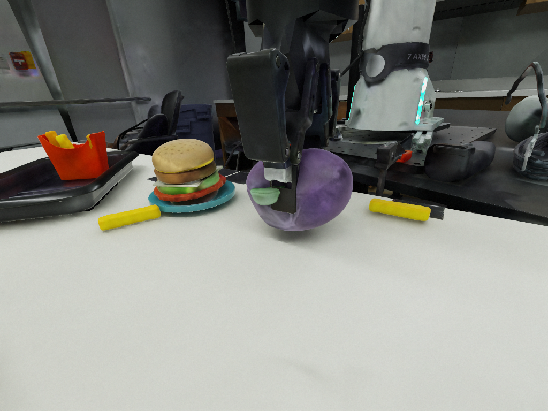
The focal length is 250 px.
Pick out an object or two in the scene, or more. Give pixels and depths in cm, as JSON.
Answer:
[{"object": "tomato slice", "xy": [196, 193], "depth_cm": 26.4}, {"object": "purple toy eggplant", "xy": [327, 183], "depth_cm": 17.7}, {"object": "red carton", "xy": [86, 166], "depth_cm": 38.6}, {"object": "lettuce leaf", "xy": [179, 191], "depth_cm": 26.4}, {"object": "black chair", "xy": [172, 109], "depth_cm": 183.2}]

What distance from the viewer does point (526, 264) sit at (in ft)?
0.572

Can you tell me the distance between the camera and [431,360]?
114 mm

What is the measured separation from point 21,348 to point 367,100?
1.760ft

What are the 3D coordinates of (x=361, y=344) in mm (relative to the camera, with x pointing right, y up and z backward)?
(43, -68, -123)

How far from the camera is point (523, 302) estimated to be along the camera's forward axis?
14.4 centimetres

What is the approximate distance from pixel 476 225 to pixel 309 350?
0.204 metres

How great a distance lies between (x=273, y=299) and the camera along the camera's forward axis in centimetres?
15.2

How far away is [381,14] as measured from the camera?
42.0cm

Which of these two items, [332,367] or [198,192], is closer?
[332,367]

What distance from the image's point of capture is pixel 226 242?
214mm

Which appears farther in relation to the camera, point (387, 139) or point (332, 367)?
point (387, 139)

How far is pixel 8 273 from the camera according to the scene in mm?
185

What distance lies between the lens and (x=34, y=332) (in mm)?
136

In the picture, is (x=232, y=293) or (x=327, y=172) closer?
(x=232, y=293)

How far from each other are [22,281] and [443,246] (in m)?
0.310

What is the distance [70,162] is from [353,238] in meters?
0.418

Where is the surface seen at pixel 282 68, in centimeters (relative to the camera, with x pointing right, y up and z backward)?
(0.5, 7.1, -13.1)
